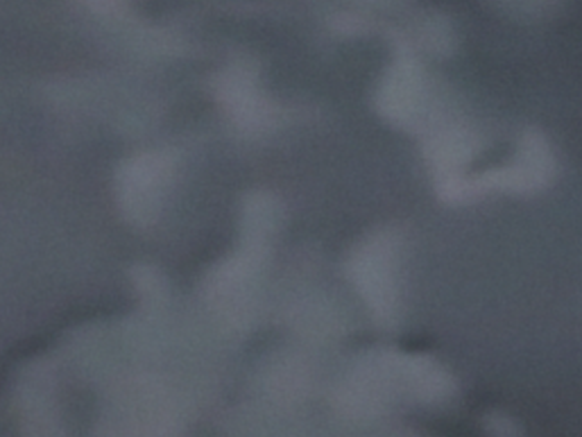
Estimate the camera's range to the spot at pixel 485,87. Tell me briefly. -> In camera coordinates, the spot at pixel 485,87 has a depth of 16.5 inches.
What's the range from the camera to the spot at pixel 21,136? Tell me briefly. -> The camera is separated from the spot at pixel 21,136 by 17.0 inches.
how far away is the spot at pixel 279,424 from the camera in this shot
Tell me briefly. -> Looking through the camera, the spot at pixel 279,424 is about 15.1 inches away.
